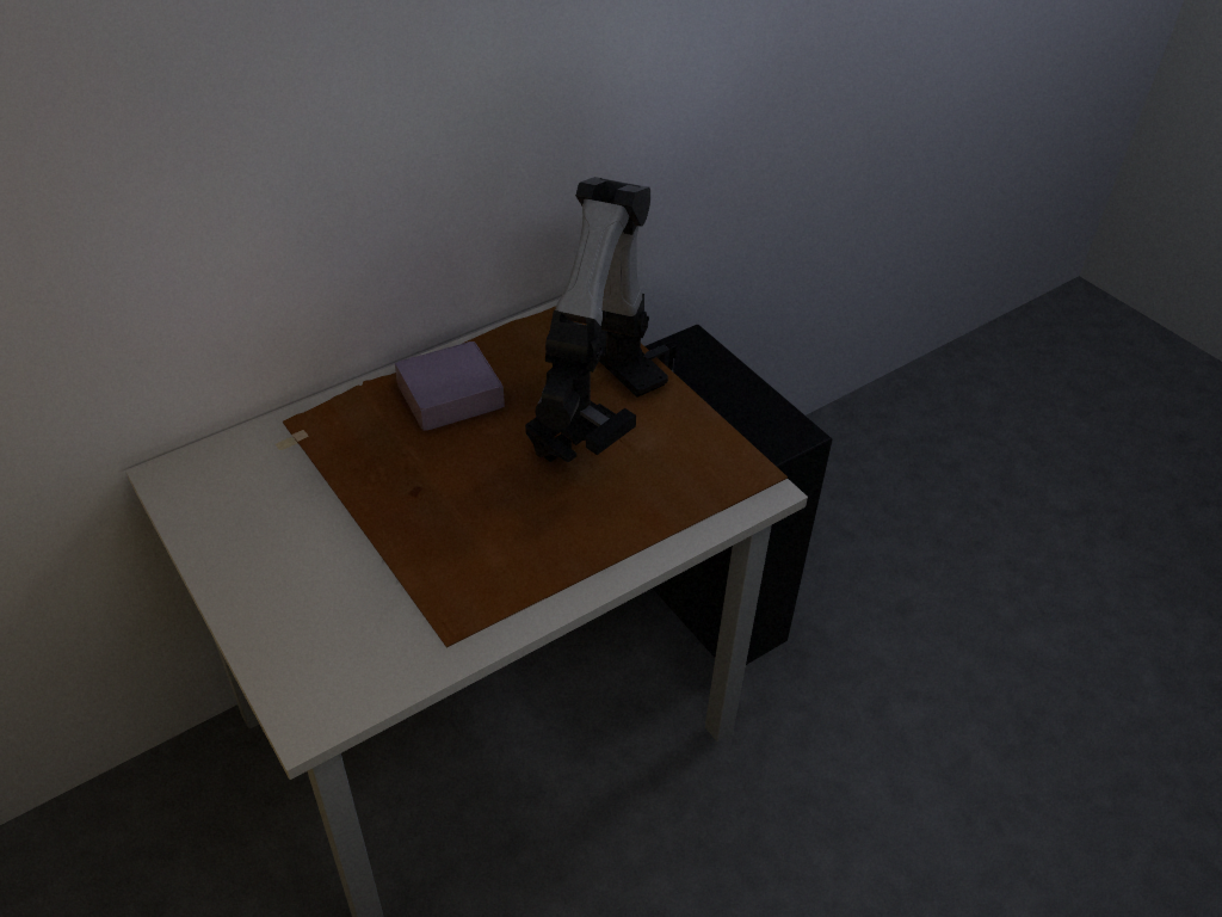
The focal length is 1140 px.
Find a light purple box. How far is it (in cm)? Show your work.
Pixel: (432, 380)
Edge pixels: (404, 398), (493, 371)
Size in pixels = √((493 - 404)² + (398 - 371)²) = 93 px
Actual size ≈ 16.5 cm
Depth = focal length · actual size / size in pixels = 1140 · 16.5 / 93 = 202.3 cm
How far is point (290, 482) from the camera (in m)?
1.899
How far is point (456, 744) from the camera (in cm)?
238.5
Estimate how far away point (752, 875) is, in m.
2.197
